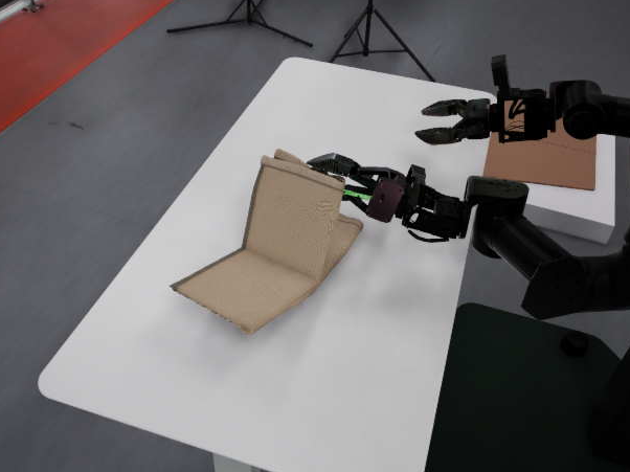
Prompt: Taking the long tan folded strip at x=290, y=189 as the reference, how far behind it is the white box at x=584, y=220 in depth? (in feet)
Response: The distance from the camera to the white box at x=584, y=220 exceeds that to the long tan folded strip at x=290, y=189 by 4.2 ft.

Prompt: Taking point x=125, y=344 as the reference, how far behind it is point x=601, y=344 in depth? (in feet)
Response: The distance from the camera to point x=601, y=344 exceeds that to point x=125, y=344 by 2.1 ft.

Prompt: Taking point x=407, y=351 as the reference, how far behind it is point x=447, y=419 in depth? (in feet)
Response: The distance from the camera to point x=447, y=419 exceeds that to point x=407, y=351 by 1.5 ft.

Prompt: Taking point x=401, y=125 as the reference, how far behind it is point x=587, y=320 in depth? (in feet)
Response: The distance from the camera to point x=587, y=320 exceeds that to point x=401, y=125 by 1.9 ft.

